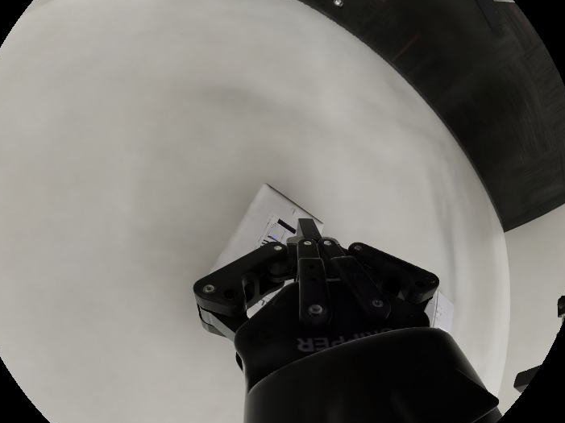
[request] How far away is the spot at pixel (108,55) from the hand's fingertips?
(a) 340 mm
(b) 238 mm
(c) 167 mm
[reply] (a)
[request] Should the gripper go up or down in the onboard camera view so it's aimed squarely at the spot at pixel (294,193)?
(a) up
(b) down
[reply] (a)
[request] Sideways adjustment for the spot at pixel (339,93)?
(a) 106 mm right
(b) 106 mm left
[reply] (a)
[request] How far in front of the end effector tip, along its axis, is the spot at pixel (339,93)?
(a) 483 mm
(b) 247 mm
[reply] (b)
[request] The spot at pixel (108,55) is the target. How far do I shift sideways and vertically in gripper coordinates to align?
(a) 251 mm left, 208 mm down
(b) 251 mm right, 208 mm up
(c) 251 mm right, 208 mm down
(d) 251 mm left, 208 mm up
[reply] (d)
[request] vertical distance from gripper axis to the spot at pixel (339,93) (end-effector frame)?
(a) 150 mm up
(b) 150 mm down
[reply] (a)
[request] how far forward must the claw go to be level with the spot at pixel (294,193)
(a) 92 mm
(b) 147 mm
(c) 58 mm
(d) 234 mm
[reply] (c)
